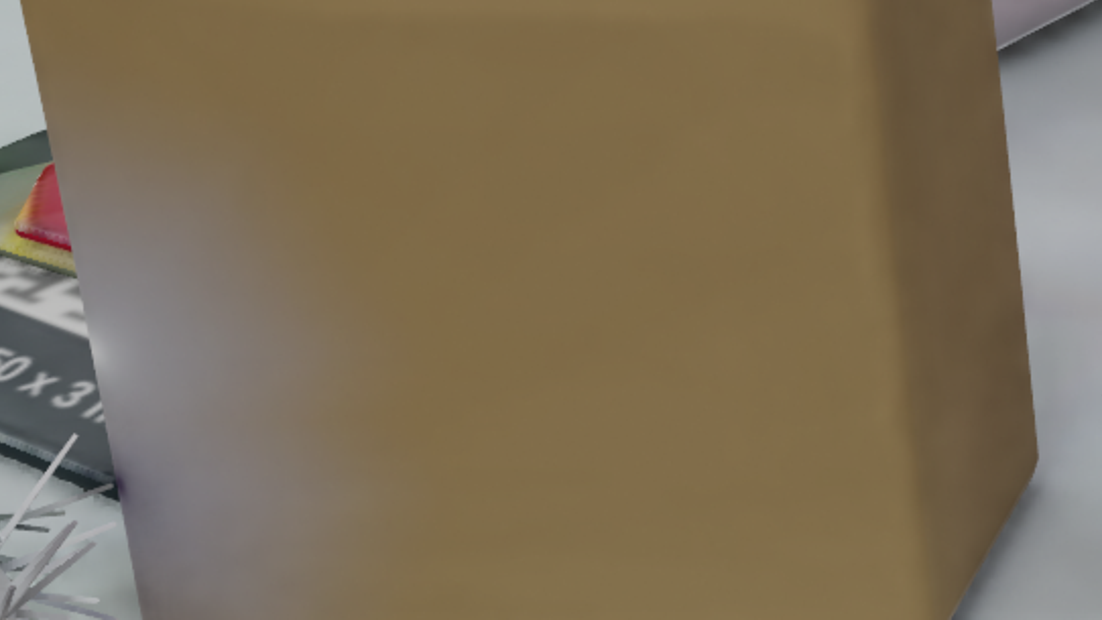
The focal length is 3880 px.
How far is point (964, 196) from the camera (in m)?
0.43
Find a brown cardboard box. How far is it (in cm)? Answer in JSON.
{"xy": [680, 240], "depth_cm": 41.3}
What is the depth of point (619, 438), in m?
0.42
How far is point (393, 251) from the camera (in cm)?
42.3
